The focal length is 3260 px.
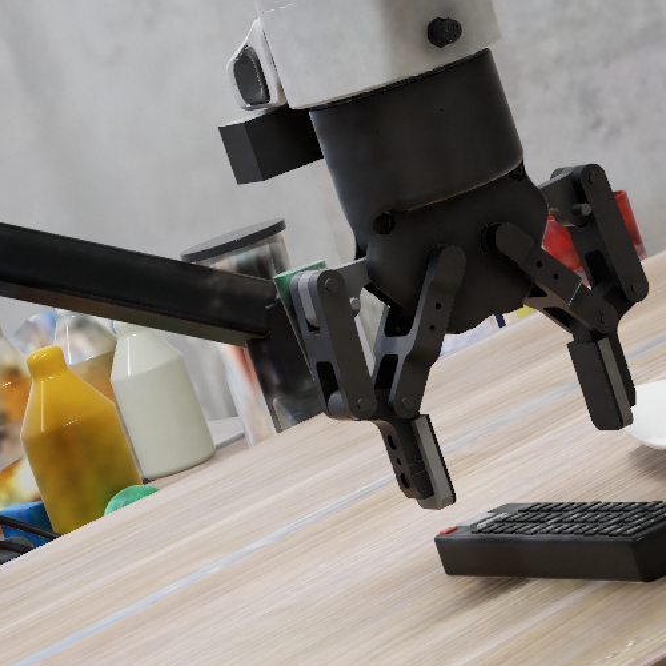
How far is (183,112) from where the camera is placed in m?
3.01

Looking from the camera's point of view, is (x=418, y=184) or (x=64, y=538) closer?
(x=418, y=184)

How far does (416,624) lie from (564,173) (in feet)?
0.62

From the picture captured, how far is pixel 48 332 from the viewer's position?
9.599 ft

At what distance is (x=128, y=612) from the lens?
153.7cm

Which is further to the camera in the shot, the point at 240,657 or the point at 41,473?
the point at 41,473

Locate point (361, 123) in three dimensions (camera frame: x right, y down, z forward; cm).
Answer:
(1.1, -8.0, 124.3)

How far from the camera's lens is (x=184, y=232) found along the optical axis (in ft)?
10.05

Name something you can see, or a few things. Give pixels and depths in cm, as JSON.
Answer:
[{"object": "black tv remote", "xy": [662, 544], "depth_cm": 121.6}]

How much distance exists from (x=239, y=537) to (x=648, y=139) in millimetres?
1020

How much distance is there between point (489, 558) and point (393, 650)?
0.08m

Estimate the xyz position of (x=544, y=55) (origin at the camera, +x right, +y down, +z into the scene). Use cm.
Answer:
(17.1, -22.5, 263.6)

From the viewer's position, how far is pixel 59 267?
7.476 feet

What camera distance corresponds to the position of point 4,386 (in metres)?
2.84

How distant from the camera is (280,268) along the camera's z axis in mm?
2707

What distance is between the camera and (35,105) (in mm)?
3182

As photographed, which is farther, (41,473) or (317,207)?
(317,207)

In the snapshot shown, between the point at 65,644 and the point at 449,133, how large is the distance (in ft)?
1.27
